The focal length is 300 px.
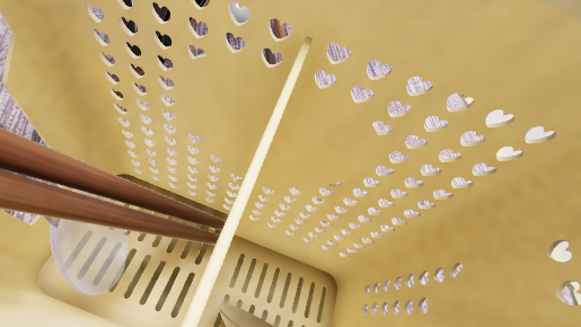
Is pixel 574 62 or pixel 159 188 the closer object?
pixel 574 62

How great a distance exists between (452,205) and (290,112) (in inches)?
2.22

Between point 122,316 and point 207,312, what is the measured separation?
1.59 inches

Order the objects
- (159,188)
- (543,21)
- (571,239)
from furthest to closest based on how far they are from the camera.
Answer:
(159,188) → (571,239) → (543,21)

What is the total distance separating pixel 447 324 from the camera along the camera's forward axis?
0.09 meters

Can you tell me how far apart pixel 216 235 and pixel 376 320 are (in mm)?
73

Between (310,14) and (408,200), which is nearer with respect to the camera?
(310,14)

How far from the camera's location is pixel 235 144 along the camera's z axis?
0.322ft

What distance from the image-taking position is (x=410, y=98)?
68 mm

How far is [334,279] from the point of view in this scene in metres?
0.17

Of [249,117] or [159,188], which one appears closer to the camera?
[249,117]

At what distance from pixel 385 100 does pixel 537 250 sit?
0.169ft

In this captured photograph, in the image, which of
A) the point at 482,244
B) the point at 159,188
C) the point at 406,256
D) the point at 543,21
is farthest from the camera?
the point at 159,188

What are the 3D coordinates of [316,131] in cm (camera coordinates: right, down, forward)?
(0.6, -0.9, 8.3)

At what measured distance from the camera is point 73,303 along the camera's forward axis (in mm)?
111

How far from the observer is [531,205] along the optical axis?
0.264 feet

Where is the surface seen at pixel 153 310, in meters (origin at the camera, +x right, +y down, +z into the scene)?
(-0.055, 0.058, 0.118)

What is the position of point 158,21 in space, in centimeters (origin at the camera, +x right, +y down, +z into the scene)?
(-3.2, -3.4, 6.7)

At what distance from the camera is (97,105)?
100 millimetres

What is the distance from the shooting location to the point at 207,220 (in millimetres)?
118

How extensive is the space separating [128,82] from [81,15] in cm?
2.1

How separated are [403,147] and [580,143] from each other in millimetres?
33

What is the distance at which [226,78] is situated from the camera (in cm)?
7.6
